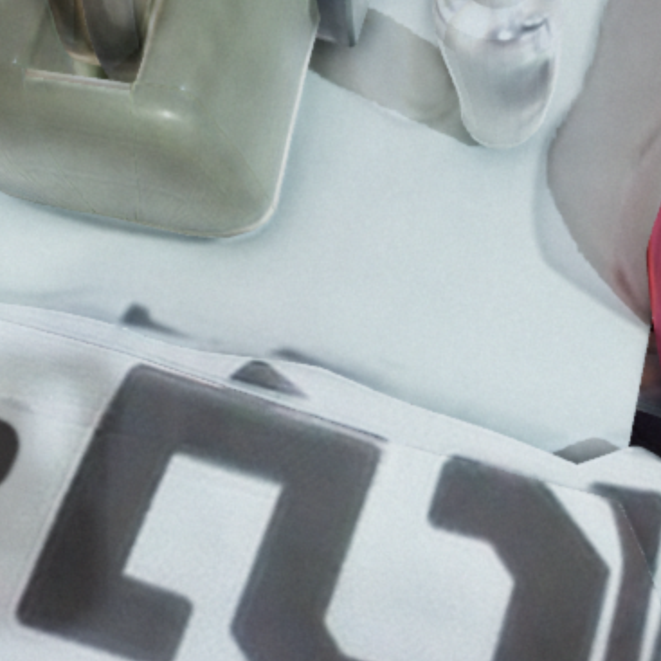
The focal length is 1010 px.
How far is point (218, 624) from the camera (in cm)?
29.3
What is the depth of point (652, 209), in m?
0.357
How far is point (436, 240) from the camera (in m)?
0.350
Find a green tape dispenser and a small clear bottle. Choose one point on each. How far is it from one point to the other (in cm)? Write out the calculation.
Green tape dispenser: at (190, 71), depth ≈ 27.3 cm
Small clear bottle: at (479, 9), depth ≈ 28.1 cm
Difference across the image ≈ 8.1 cm
Depth difference = 28.1 - 27.3 = 0.8 cm
Distance = √(difference across the image² + depth difference²) = √(8.1² + 0.8²) = 8.1 cm
